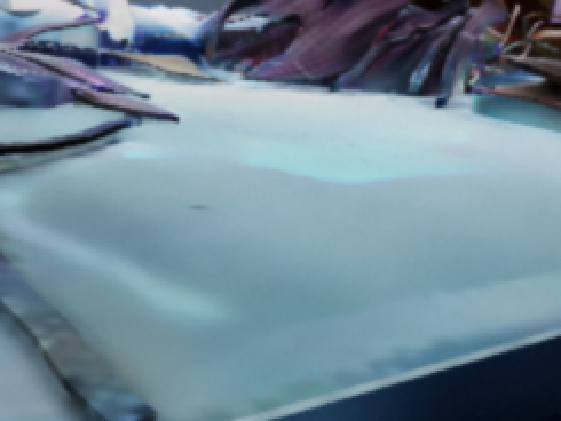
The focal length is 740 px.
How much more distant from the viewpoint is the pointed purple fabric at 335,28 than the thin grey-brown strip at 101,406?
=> Around 54.4cm deeper.
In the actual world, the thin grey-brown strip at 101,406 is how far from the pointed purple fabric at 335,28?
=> roughly 58.0cm
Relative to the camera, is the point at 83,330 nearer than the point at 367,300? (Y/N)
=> Y
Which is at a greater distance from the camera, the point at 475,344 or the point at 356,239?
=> The point at 356,239 is deeper.
